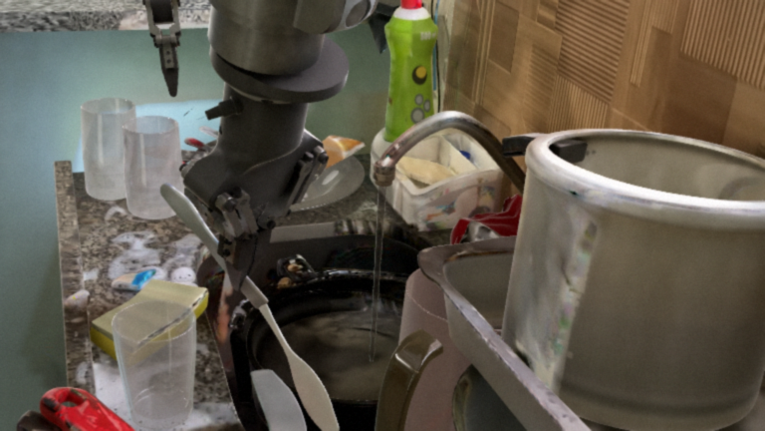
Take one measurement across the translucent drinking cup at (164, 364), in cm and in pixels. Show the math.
Physical span ≈ 6.2 cm
Endpoints: (118, 364), (194, 364)
Span in the image = 194 − 118 = 76 px
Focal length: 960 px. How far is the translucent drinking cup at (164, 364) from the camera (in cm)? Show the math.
Depth = focal length × physical span ÷ span in the image = 960 × 6.2 ÷ 76 = 78.3 cm
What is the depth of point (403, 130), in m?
1.296
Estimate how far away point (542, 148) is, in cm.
70.7
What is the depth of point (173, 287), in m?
0.982
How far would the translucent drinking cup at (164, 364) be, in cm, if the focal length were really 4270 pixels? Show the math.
Depth = focal length × physical span ÷ span in the image = 4270 × 6.2 ÷ 76 = 348.3 cm
